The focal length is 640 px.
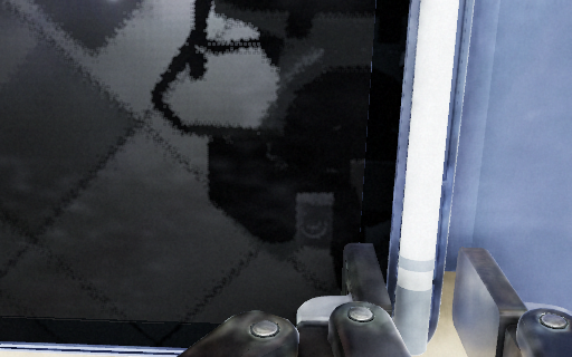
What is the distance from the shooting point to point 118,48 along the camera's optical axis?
0.526 feet

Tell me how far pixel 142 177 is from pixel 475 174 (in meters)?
0.09

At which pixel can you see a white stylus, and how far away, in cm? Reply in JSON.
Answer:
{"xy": [426, 128], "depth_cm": 15.6}

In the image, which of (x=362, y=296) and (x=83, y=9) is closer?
(x=362, y=296)

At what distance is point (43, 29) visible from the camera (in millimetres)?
159

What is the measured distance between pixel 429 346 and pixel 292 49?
0.10 metres

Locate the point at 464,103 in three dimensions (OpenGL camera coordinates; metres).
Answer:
(0.047, 0.020, -0.170)

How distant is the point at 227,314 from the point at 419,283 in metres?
0.05

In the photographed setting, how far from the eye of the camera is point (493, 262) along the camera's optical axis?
154mm

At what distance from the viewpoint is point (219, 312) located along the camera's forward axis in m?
0.18

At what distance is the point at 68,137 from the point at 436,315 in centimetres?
11.0

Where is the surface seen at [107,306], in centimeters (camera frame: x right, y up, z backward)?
(-5.0, -3.6, -18.0)

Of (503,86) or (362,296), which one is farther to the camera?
(503,86)

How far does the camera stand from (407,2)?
15.6 centimetres

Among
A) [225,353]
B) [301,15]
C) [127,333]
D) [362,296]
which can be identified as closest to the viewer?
[225,353]

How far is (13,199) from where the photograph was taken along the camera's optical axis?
0.17m

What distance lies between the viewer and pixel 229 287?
7.00 inches

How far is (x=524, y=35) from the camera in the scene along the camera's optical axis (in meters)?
0.17
